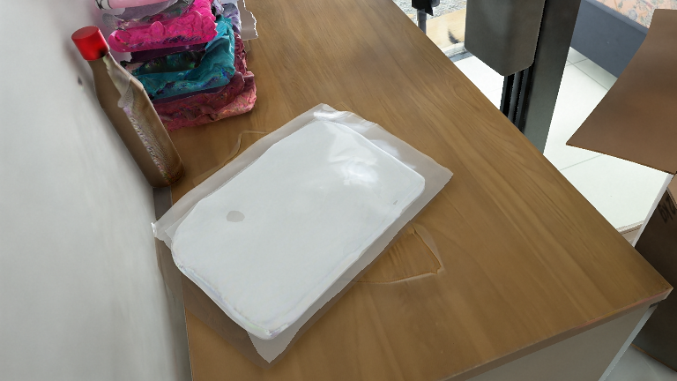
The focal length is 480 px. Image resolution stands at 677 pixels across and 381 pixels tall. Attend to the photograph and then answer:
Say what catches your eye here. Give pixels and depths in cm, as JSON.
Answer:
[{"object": "plastic bag", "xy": [403, 167], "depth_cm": 61.6}, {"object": "brown bottle", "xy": [107, 84], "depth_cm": 55.5}]

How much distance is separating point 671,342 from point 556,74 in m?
0.752

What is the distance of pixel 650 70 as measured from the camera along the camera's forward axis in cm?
65.9

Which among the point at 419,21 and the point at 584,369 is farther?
the point at 419,21

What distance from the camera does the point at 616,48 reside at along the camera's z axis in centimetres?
216.5

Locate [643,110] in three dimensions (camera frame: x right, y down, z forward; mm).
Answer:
(386, -101, 603)

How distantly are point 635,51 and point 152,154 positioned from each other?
7.135 ft

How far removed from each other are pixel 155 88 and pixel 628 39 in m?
2.120

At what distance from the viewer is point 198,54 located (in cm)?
69.9

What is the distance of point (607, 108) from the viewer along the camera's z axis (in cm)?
62.4

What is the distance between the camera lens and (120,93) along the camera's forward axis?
1.846 feet

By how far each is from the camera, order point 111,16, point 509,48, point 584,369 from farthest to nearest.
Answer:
point 509,48 → point 111,16 → point 584,369

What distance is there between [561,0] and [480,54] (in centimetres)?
19.9

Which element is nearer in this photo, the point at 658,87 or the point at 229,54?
the point at 658,87

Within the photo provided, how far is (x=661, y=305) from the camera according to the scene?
2.132ft

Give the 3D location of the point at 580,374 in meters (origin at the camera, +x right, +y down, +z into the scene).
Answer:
(0.302, 0.230, 0.597)

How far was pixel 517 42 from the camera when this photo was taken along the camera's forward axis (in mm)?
1037

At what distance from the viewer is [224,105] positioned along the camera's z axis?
756 millimetres
